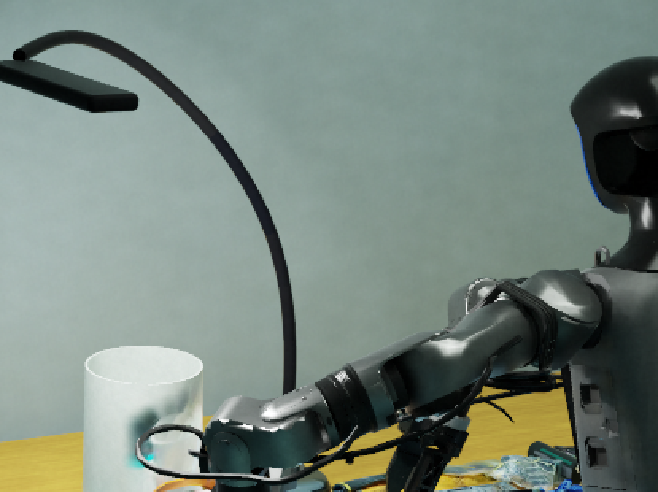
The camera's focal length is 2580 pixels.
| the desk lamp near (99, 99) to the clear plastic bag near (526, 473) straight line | 0.86 metres |
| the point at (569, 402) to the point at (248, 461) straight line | 0.39 metres |
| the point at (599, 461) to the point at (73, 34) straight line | 0.65 metres |
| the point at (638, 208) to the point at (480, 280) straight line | 0.22 metres |
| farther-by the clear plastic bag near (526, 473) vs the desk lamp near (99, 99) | 0.65 metres |
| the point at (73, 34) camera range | 2.47 metres |
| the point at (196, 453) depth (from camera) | 2.32 metres |
